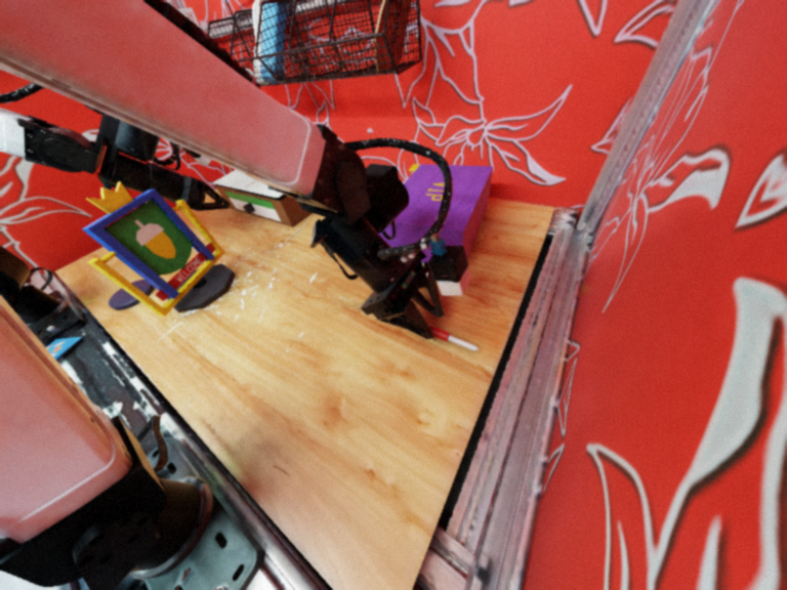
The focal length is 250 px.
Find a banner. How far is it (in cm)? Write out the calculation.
Position in the image: (176, 281)
Edge pixels: (171, 286), (203, 254)
Size in pixels = sqrt((203 - 171)**2 + (286 - 254)**2) = 45 px
Real size ~ 9.1 cm
Distance from the camera = focal length * real size / size in pixels = 250 * 9.1 / 45 = 50.6 cm
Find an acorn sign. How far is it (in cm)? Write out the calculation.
Position in the image: (171, 254)
Edge pixels: (135, 255), (172, 221)
Size in pixels = sqrt((172 - 135)**2 + (255 - 221)**2) = 50 px
Real size ~ 9.0 cm
Distance from the camera = focal length * real size / size in pixels = 250 * 9.0 / 50 = 45.0 cm
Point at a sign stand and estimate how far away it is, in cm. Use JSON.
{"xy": [219, 280], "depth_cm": 52.5}
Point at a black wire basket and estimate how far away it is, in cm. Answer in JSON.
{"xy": [350, 74], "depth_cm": 48.3}
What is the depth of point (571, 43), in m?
0.41
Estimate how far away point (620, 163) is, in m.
0.46
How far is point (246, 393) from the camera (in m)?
0.36
